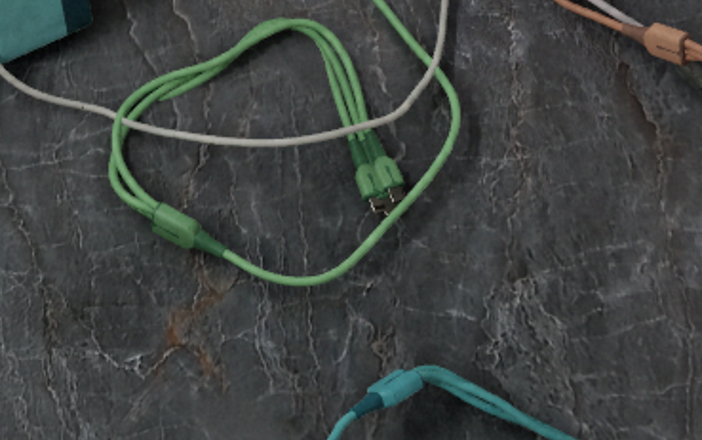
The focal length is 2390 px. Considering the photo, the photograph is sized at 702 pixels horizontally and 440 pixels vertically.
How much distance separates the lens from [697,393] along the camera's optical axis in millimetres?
992

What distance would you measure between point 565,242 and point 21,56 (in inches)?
9.56

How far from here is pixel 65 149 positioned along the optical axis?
39.01 inches

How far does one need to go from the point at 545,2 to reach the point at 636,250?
0.399ft

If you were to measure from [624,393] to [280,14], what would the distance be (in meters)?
0.220

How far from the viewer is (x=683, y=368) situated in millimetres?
996

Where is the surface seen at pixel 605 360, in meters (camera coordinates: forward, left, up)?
(0.992, -0.106, -0.058)

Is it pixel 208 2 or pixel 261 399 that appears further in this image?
pixel 208 2

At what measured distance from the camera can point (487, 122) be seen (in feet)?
3.372

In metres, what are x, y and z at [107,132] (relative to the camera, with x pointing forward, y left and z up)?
(0.997, 0.102, 0.037)

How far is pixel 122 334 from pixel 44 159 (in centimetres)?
8.4

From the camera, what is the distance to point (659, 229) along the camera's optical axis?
102.0 cm

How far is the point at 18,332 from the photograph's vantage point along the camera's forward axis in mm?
955

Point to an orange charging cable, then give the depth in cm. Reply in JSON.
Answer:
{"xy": [655, 39], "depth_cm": 102.5}

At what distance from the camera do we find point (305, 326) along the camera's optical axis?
976 mm

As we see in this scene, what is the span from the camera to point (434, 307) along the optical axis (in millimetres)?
989

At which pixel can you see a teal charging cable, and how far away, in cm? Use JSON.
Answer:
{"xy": [398, 387], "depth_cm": 93.5}
